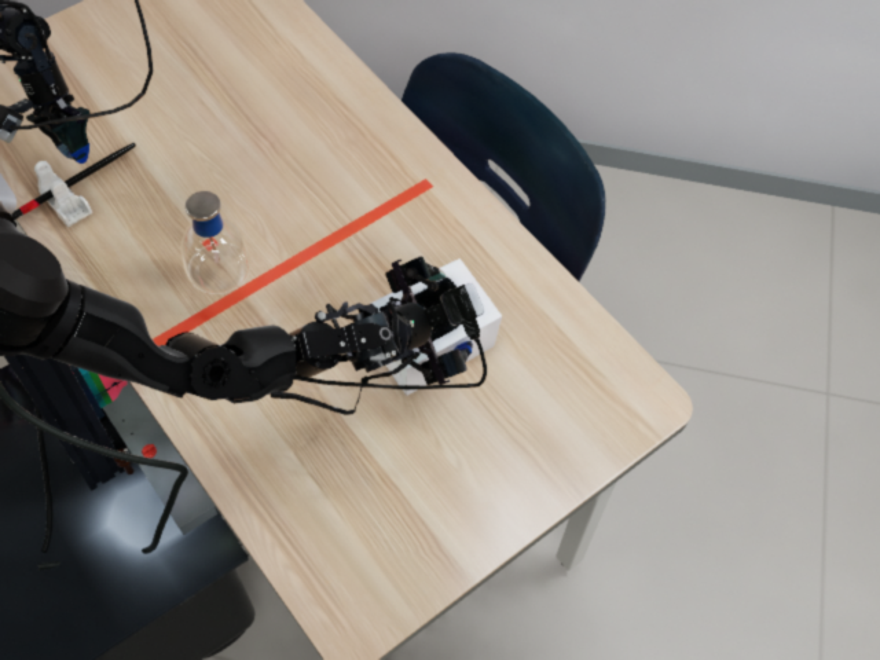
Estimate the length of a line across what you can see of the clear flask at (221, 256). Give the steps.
Physical span ~ 9.2 cm
Endpoints: (183, 265), (248, 250)
Span in the image = sqrt((248 - 183)**2 + (265 - 250)**2) = 67 px
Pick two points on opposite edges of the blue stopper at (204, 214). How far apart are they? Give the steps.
Physical span ~ 6.3 cm
Endpoints: (201, 191), (207, 237)
Span in the image = sqrt((207 - 201)**2 + (237 - 191)**2) = 46 px
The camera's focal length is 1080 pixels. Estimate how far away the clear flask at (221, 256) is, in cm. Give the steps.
Distance from the camera = focal length * physical span / span in the image = 1080 * 9.2 / 67 = 148.3 cm
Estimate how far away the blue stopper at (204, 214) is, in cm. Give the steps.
Distance from the camera = focal length * physical span / span in the image = 1080 * 6.3 / 46 = 147.9 cm
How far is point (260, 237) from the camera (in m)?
1.599
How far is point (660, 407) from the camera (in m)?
1.472
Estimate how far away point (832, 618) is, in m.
2.056
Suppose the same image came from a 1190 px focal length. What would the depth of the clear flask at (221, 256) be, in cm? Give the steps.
Distance from the camera = focal length * physical span / span in the image = 1190 * 9.2 / 67 = 163.4 cm
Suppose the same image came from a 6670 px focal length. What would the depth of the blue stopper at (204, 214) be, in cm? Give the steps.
Distance from the camera = focal length * physical span / span in the image = 6670 * 6.3 / 46 = 913.5 cm
